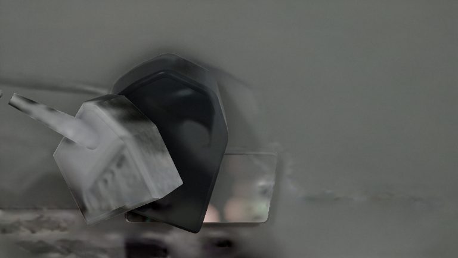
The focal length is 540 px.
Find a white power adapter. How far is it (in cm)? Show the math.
Pixel: (135, 165)
Endpoints: (57, 165), (140, 111)
Apparent size = √((140 − 57)² + (165 − 111)²) = 99 px
Real size ≈ 3.9 cm
Distance = focal length × real size / apparent size = 540 × 3.9 / 99 = 21.3 cm
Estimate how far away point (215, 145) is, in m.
0.244
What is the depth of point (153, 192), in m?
0.196
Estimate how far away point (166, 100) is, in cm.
23.3
